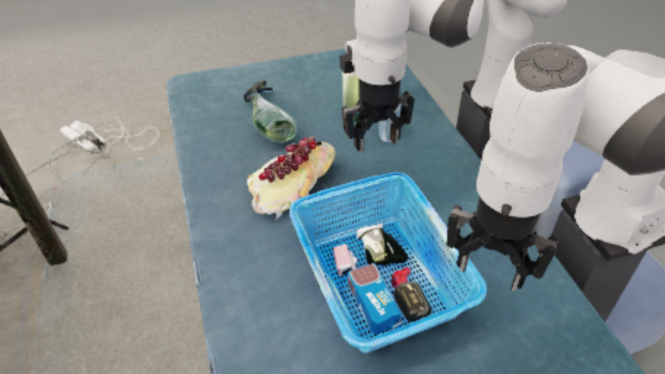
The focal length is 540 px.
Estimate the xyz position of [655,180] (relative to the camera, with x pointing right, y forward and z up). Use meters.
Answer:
(0.616, 0.984, 0.012)

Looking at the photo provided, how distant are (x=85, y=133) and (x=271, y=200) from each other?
164.1 cm

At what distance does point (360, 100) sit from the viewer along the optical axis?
3.149 ft

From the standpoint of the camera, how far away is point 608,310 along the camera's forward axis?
4.246ft

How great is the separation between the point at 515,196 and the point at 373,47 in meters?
0.395

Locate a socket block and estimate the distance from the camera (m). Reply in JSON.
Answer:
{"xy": [85, 142], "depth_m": 2.468}

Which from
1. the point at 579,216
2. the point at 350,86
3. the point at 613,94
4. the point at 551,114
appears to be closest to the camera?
the point at 551,114

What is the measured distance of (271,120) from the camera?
1.318 metres

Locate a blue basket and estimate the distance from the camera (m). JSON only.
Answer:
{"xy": [301, 219], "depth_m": 1.082}

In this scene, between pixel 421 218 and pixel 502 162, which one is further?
pixel 421 218

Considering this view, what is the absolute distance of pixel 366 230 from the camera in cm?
112.6

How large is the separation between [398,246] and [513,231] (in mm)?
484

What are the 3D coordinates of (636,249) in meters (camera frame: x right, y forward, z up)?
(0.627, 1.072, -0.129)

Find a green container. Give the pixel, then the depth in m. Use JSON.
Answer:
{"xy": [262, 111], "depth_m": 1.346}

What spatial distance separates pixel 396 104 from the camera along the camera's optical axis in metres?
0.985

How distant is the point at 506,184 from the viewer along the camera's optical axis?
1.866 ft

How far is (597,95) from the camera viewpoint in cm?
53.8

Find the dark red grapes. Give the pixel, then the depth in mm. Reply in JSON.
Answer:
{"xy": [282, 171], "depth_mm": 1149}

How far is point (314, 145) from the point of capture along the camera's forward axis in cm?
119.8

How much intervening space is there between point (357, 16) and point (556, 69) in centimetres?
42.4

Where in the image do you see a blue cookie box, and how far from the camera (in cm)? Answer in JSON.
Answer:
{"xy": [371, 301], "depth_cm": 97.8}

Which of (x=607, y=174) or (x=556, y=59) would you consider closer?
(x=556, y=59)
